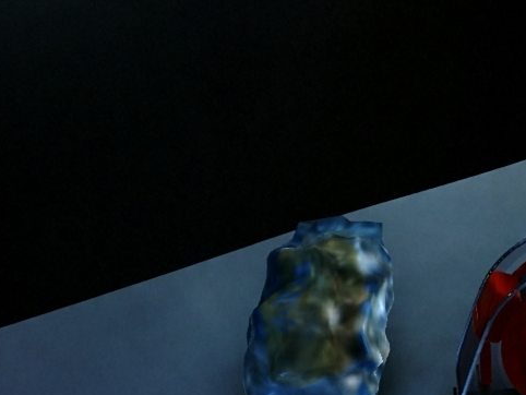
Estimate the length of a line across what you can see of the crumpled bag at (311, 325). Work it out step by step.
Real span: about 4.2 cm
Edges: (248, 320), (385, 332)
Span in the image = sqrt((385 - 248)^2 + (332 - 320)^2) = 138 px
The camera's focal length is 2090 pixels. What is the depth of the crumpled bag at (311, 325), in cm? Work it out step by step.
Distance from the camera = focal length * real span / span in the image = 2090 * 4.2 / 138 = 63.6 cm
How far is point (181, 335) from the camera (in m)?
0.686
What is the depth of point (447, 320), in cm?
68.5
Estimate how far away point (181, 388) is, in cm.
65.8
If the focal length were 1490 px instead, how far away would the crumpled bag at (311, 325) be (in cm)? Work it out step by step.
Distance from the camera = focal length * real span / span in the image = 1490 * 4.2 / 138 = 45.3 cm
